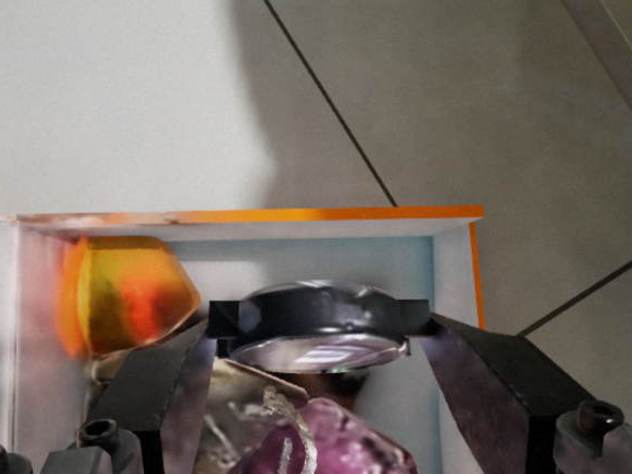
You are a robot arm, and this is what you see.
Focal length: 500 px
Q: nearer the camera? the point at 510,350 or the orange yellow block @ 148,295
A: the point at 510,350
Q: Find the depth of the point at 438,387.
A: roughly 10.9 inches
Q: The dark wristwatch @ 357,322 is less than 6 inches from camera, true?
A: yes
